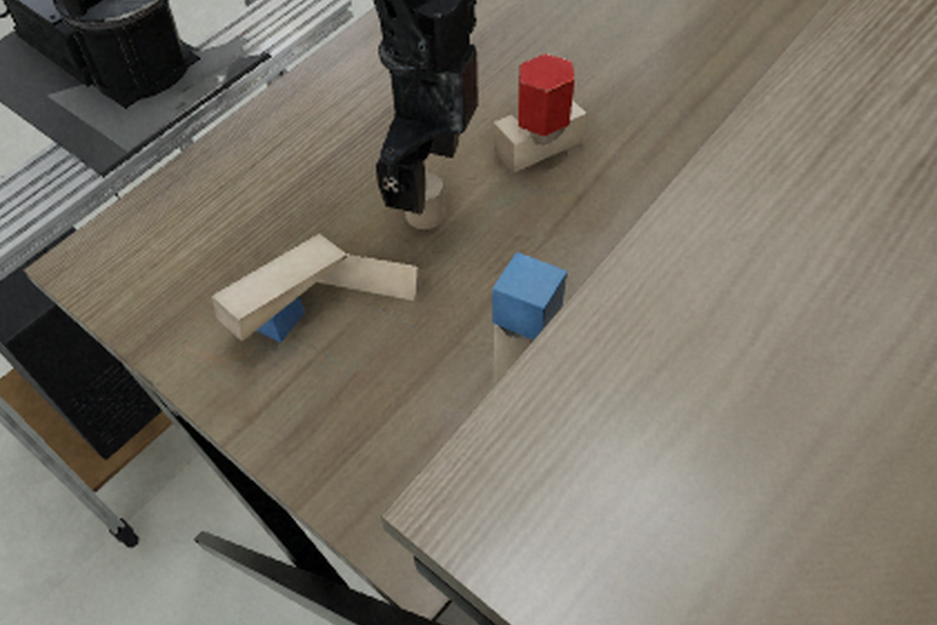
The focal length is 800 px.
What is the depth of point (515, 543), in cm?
31.3
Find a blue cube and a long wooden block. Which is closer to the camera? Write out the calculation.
Blue cube: pixel (517, 296), depth ≈ 39.6 cm
Long wooden block: pixel (241, 301), depth ≈ 51.3 cm
Compare the depths: 39.6 < 51.3
Closer: blue cube
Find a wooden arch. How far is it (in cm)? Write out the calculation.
Location: (508, 139)
Edge pixels: (494, 148), (584, 126)
Apparent size = √((584 - 494)² + (148 - 126)²) = 93 px
Physical size ≈ 6.9 cm
Distance from the camera = focal length · physical size / apparent size = 800 · 6.9 / 93 = 59.4 cm
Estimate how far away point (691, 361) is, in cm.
34.8
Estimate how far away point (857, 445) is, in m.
0.317
